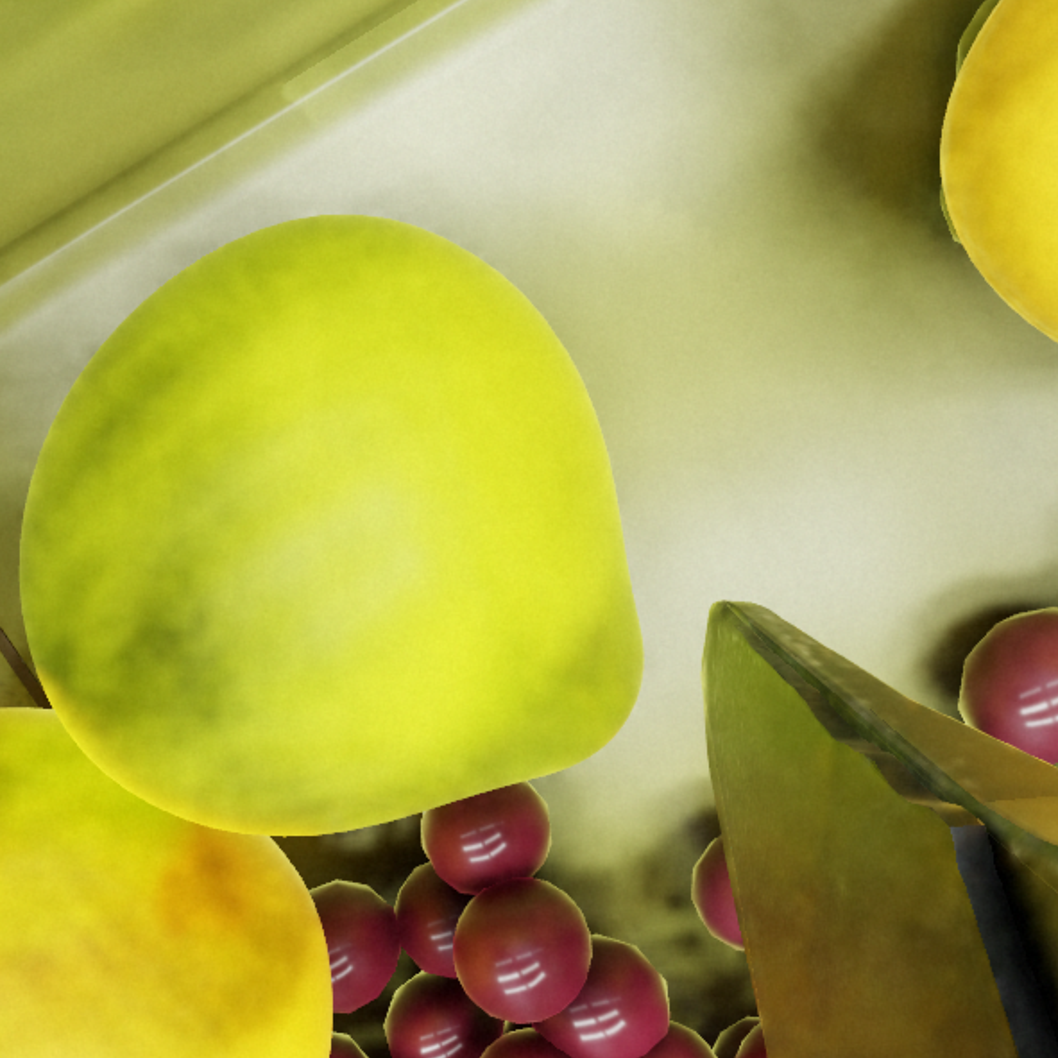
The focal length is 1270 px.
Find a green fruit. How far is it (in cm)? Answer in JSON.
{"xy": [421, 466], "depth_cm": 11.6}
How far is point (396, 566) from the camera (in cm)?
11.6
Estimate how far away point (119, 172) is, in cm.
18.2
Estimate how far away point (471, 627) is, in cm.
12.2
